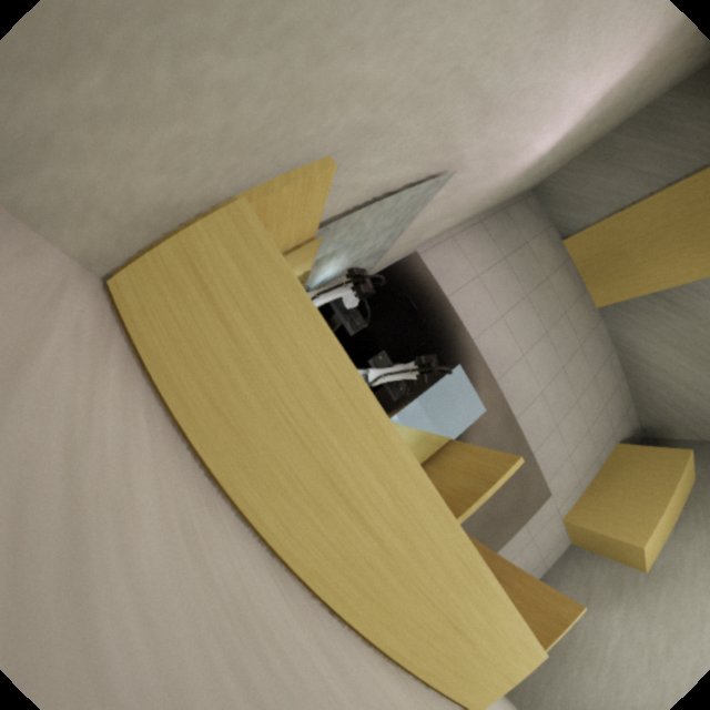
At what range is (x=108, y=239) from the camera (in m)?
0.367

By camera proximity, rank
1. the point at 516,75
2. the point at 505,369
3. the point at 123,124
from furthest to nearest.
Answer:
the point at 505,369, the point at 516,75, the point at 123,124

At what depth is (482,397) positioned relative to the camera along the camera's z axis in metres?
2.450

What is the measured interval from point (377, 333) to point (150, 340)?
1.456 m

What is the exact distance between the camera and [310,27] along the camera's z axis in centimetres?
23.5

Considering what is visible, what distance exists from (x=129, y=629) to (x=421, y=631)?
59.9cm

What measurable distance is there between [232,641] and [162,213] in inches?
21.76

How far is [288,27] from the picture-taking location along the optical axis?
0.730 ft

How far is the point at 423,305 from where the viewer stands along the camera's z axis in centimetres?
240.4

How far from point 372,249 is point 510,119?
86.1 centimetres

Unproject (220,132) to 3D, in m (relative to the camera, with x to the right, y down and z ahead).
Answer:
(-0.178, -0.294, 0.337)

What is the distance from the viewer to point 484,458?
67.6 cm

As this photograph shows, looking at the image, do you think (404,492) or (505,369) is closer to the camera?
(404,492)

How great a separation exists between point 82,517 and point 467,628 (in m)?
0.738

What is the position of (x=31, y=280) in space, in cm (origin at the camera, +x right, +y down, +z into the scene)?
(-33.3, -7.7, 21.2)

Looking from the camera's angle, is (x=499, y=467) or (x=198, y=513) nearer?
(x=198, y=513)

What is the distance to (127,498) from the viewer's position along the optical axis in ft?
0.712

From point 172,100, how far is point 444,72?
481 millimetres

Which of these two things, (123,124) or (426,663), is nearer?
(123,124)

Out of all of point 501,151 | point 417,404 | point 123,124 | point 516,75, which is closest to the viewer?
point 123,124

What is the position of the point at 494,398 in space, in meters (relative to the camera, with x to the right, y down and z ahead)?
(1.131, 0.356, 2.477)

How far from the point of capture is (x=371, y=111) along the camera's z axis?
473 mm

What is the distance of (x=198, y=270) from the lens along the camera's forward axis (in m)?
0.462
